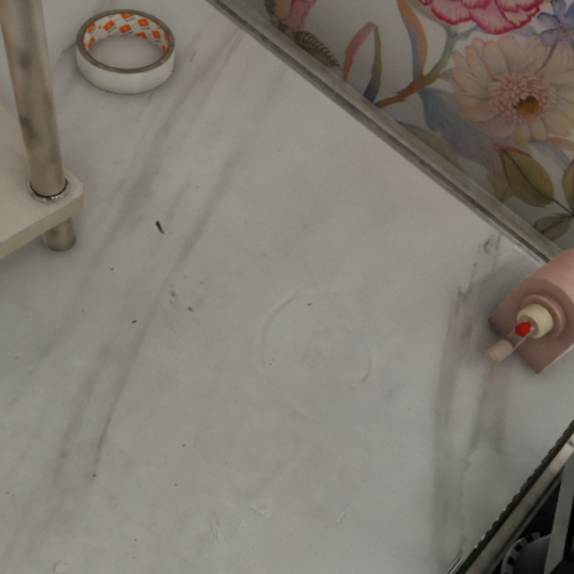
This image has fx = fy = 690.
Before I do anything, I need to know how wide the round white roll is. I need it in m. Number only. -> 0.088
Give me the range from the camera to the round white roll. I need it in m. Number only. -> 0.678
